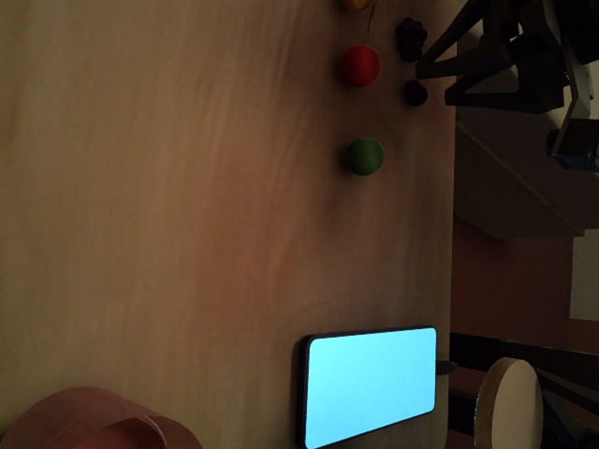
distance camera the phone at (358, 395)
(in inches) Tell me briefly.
12.7 inches or so.
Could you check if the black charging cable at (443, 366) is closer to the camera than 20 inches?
yes
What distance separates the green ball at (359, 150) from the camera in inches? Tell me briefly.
Approximately 12.5 inches.
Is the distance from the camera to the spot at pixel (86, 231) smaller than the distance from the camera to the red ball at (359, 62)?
yes
